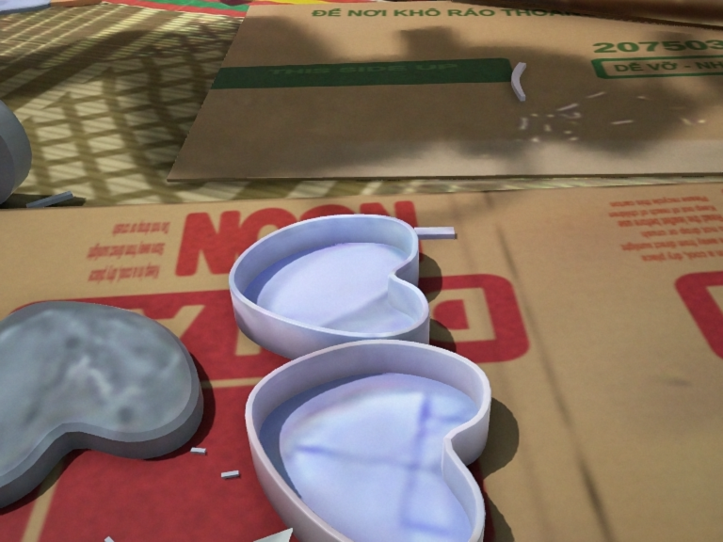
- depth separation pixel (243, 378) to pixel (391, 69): 22.5 cm
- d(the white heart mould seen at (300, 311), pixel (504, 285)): 8.4 cm
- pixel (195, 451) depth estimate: 24.8 cm
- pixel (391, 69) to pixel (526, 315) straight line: 25.7 cm
